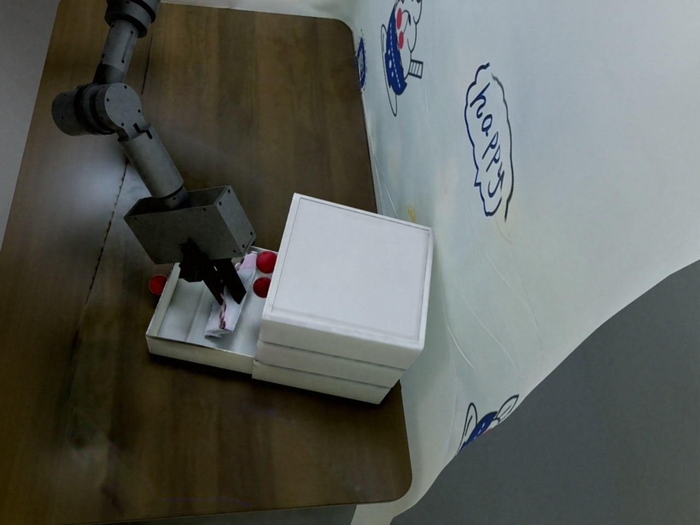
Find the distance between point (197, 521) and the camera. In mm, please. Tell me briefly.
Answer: Point (197, 521) appears at a camera distance of 1423 millimeters.
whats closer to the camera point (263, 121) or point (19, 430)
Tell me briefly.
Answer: Of point (263, 121) and point (19, 430), the camera is closer to point (19, 430).
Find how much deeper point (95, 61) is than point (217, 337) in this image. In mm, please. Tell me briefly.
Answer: The extra depth of point (95, 61) over point (217, 337) is 235 millimeters.
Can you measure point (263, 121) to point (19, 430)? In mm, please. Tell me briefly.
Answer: The real-world distance between point (263, 121) and point (19, 430) is approximately 654 millimeters.
